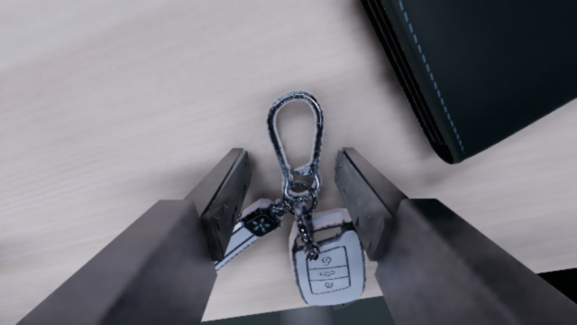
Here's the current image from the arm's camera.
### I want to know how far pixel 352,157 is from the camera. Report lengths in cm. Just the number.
6.3

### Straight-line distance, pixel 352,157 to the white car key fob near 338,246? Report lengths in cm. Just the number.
4.5

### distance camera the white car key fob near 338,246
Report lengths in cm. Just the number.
8.1

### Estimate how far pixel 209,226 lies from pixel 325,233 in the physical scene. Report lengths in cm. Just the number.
6.3

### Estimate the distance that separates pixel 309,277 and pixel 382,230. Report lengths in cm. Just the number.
7.2

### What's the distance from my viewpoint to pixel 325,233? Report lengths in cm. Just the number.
8.5

